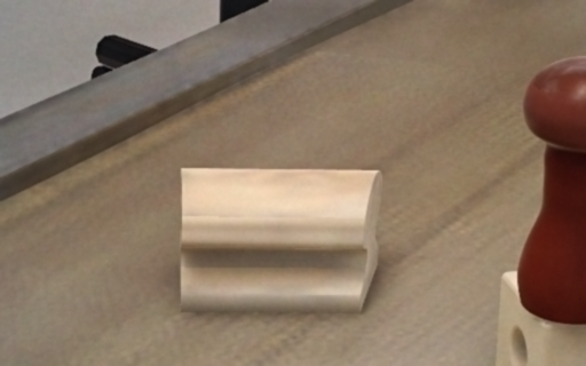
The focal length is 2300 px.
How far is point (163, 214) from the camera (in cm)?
63.9
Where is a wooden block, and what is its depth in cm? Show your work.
Location: (244, 225)
Opposite edges: (179, 240), (376, 241)
Apparent size = sqrt((376 - 179)^2 + (241 - 240)^2) = 197 px
True size ≈ 5.2 cm
Distance from the camera = focal length * true size / apparent size = 2300 * 5.2 / 197 = 60.7 cm
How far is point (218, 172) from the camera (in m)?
0.586
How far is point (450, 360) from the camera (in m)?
0.559
